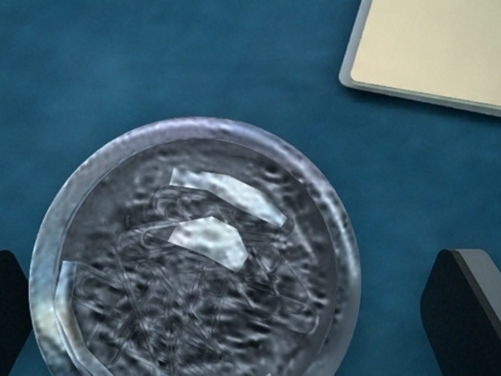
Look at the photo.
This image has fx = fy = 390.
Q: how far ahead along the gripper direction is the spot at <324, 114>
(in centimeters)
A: 4.8cm
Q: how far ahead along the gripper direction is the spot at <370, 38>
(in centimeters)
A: 5.7cm
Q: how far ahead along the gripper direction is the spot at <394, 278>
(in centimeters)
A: 1.4cm
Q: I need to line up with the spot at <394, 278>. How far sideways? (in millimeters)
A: Right 46mm
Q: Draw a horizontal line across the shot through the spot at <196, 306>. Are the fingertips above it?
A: Yes
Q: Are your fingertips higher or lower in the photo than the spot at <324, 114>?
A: Lower
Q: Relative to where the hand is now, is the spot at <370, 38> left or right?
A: Right
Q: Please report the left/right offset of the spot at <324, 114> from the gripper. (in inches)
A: Right 1.1in
